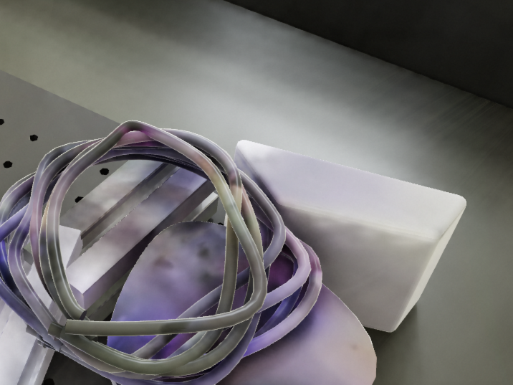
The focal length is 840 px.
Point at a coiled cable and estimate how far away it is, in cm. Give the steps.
Location: (60, 168)
Edge pixels: (49, 152), (234, 366)
Apparent size = √((234 - 49)² + (366 - 152)²) = 283 px
Real size ≈ 13.2 cm
Depth = focal length × real size / apparent size = 840 × 13.2 / 283 = 39.2 cm
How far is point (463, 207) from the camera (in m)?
0.381
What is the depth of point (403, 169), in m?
0.512
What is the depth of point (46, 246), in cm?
34.9
